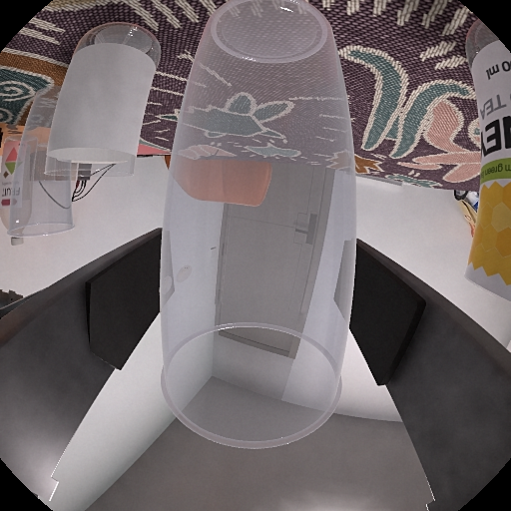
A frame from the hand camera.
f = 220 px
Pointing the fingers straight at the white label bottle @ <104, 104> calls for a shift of 75 millimeters left and 81 millimeters up.
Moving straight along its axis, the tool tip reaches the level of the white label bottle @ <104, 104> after 8 millimeters.
